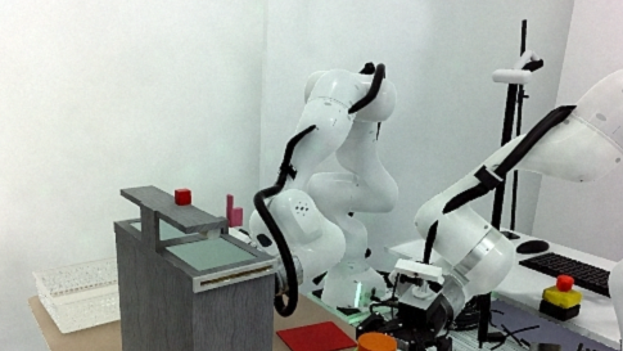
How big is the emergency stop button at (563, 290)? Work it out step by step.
Actual size ≈ 11.6 cm
Opposite edges: (557, 318), (567, 275)
Size in the image = sqrt((567 - 557)^2 + (318 - 275)^2) = 44 px
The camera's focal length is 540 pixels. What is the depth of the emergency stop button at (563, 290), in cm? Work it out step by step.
Depth = focal length * actual size / size in the image = 540 * 11.6 / 44 = 142.4 cm
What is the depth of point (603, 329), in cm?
139.5
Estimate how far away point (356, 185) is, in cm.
149.1
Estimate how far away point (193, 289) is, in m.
0.698
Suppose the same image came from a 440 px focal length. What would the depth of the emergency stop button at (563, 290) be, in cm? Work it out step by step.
Depth = focal length * actual size / size in the image = 440 * 11.6 / 44 = 116.0 cm
